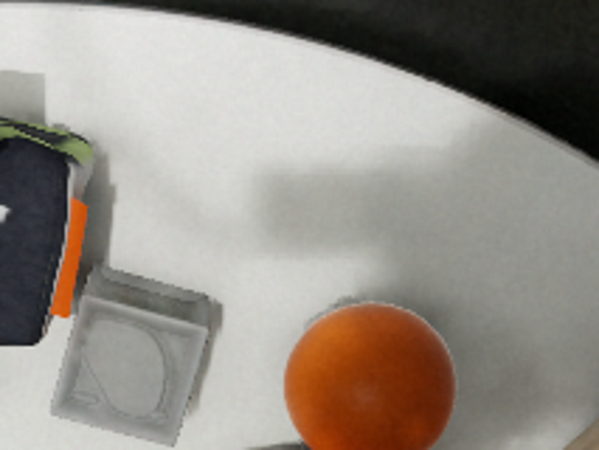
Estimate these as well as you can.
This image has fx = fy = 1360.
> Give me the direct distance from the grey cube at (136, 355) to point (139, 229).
Just about 3 inches.
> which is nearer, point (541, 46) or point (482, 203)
Point (482, 203) is closer.
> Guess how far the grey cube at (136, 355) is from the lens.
That's 22 inches.
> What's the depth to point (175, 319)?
Close to 21 inches.
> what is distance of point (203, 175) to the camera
23 inches from the camera.
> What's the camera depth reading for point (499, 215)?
It's roughly 24 inches from the lens.
